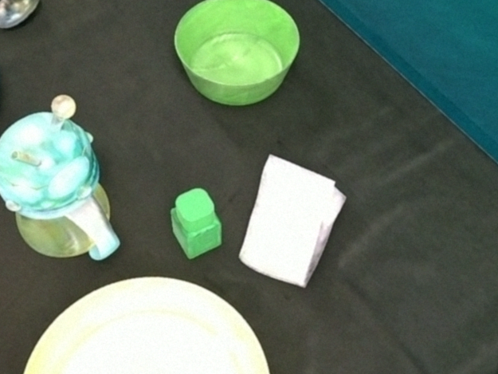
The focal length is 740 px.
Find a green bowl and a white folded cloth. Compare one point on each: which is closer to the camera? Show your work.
Green bowl: at (251, 41), depth ≈ 74.4 cm
White folded cloth: at (307, 214), depth ≈ 62.7 cm
Depths: 62.7 < 74.4
Answer: white folded cloth
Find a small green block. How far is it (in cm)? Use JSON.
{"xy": [201, 226], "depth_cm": 58.5}
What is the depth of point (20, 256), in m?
0.620
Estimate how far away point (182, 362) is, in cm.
56.6
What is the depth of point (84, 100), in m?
0.709
